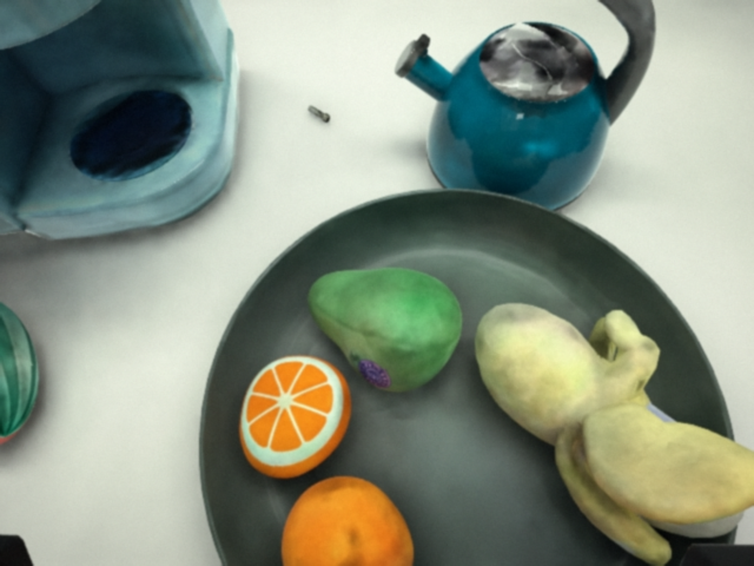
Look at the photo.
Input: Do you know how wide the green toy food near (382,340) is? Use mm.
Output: 60 millimetres.
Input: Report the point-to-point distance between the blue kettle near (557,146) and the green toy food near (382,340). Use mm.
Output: 156 millimetres.
